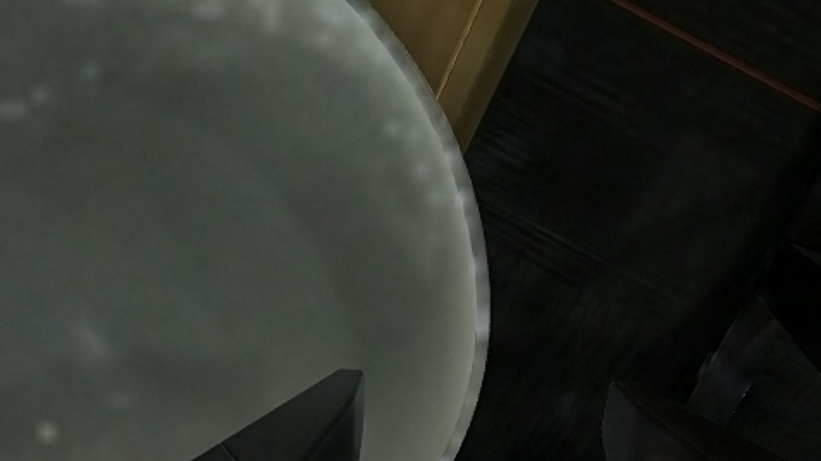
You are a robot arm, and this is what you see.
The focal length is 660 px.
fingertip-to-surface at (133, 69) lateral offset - left by 3.7 inches
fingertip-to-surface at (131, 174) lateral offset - left by 4.1 inches
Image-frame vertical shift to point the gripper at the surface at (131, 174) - up
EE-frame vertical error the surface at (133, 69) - up by 2.0 inches
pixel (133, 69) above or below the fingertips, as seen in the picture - above
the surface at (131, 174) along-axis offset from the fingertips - 4.5 inches
